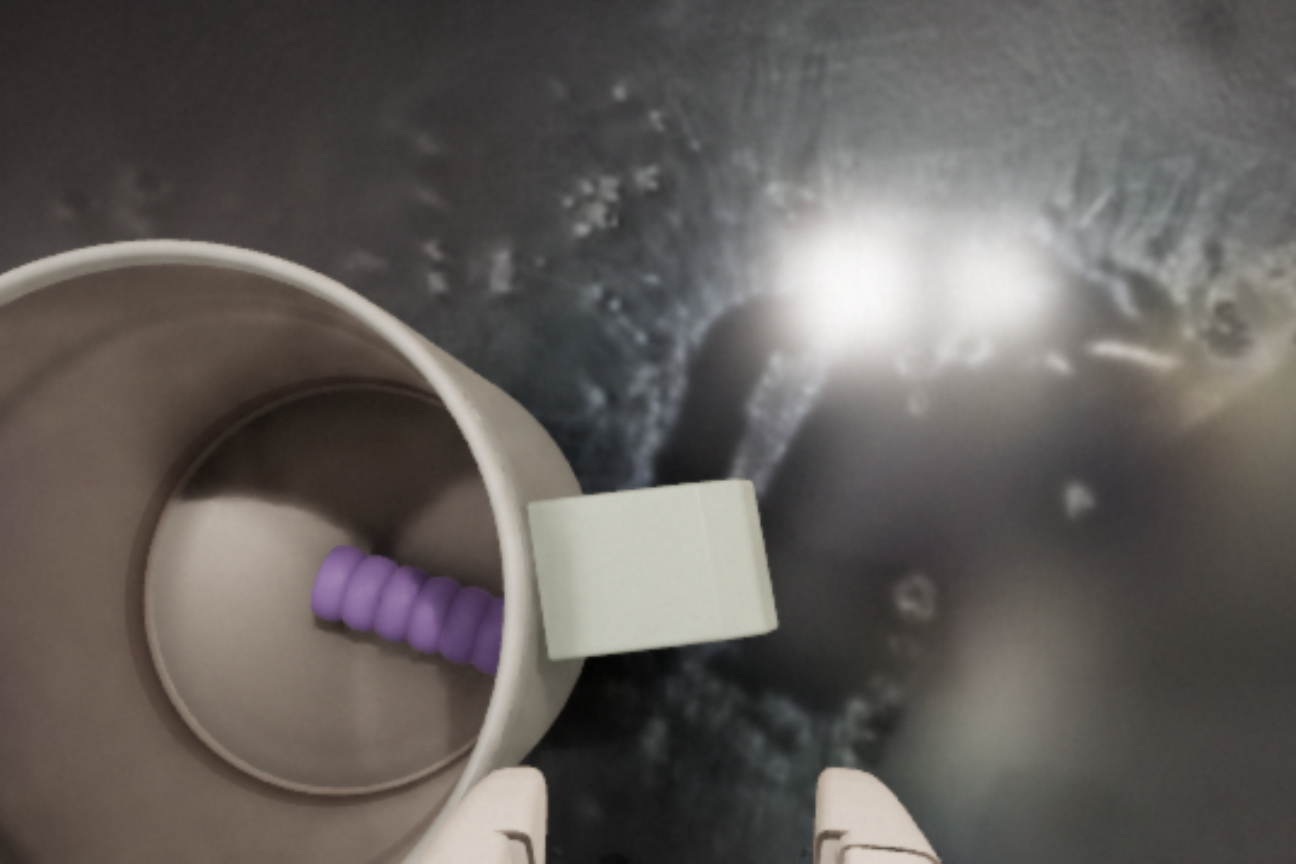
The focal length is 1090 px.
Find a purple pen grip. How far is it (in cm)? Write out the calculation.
Location: (411, 590)
Endpoints: (401, 641), (424, 570)
Size in pixels = √((424 − 401)² + (641 − 570)²) = 75 px
Actual size ≈ 1.3 cm
Depth = focal length × actual size ÷ size in pixels = 1090 × 1.3 ÷ 75 = 18.9 cm
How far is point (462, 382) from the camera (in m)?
0.138
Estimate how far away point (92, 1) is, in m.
0.237
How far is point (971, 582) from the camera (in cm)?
22.2
